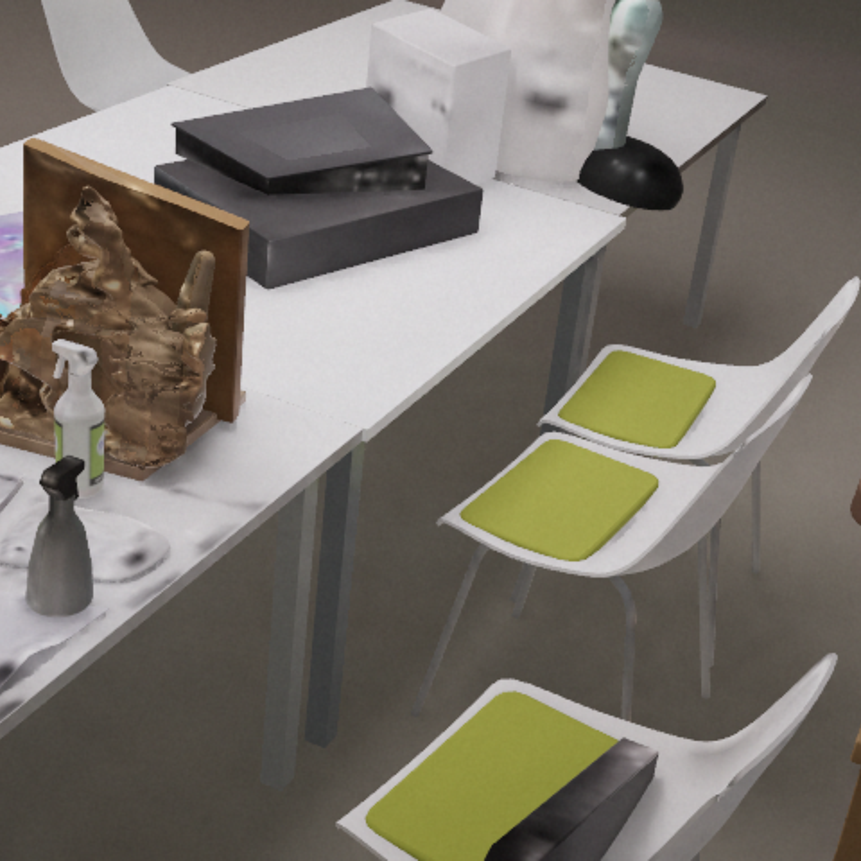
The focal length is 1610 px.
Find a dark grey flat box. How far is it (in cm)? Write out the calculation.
Position in the image: (318, 131)
Edge pixels: (175, 147), (419, 137)
Size in pixels = √((419 − 175)² + (147 − 137)²) = 244 px
True size ≈ 48.9 cm
Distance from the camera = focal length × true size / size in pixels = 1610 × 48.9 / 244 = 322.7 cm
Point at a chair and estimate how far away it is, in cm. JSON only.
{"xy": [668, 508], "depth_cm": 306.9}
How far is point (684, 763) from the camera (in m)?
2.39
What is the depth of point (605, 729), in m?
2.46
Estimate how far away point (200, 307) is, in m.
2.36
